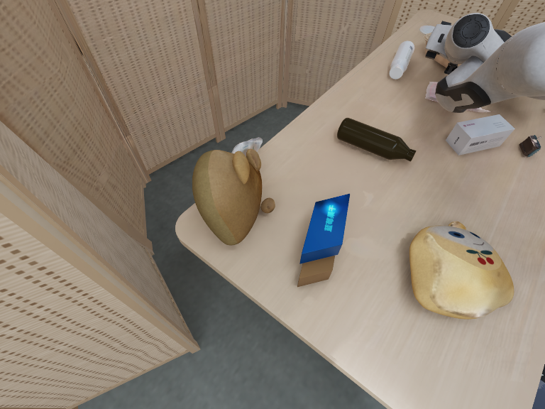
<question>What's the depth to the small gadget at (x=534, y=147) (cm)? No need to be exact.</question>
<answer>77 cm from the camera.</answer>
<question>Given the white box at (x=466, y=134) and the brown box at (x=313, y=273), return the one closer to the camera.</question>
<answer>Looks like the brown box.</answer>
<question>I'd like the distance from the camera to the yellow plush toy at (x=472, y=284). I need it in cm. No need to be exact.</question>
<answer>Looks like 52 cm.</answer>
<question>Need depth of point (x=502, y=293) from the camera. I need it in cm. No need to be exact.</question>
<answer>Point (x=502, y=293) sits about 54 cm away.</answer>
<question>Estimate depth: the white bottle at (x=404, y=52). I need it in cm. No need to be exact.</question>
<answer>99 cm, roughly.</answer>
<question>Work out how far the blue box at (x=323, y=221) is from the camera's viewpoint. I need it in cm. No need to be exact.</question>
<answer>Its depth is about 57 cm.</answer>
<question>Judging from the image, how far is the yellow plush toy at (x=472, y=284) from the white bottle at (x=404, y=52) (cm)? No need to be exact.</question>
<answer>That's roughly 79 cm.</answer>
